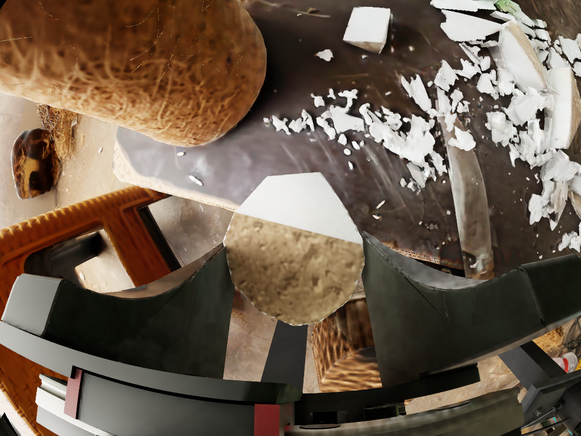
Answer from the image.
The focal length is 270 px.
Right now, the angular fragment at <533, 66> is 0.219 metres from the gripper tips.
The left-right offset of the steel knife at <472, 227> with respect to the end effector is 0.144 metres right.
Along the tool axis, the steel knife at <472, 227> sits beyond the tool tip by 0.027 metres.
